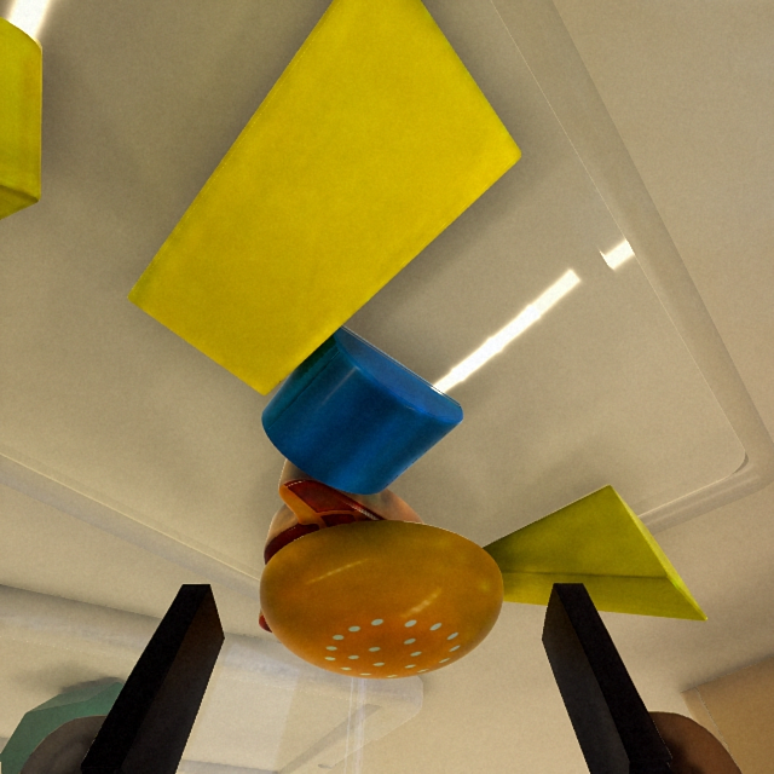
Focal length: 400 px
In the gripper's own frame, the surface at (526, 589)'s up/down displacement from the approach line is 1.6 cm down.
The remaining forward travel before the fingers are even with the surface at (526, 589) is 0.5 cm.
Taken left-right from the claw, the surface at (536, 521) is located 4.7 cm right.
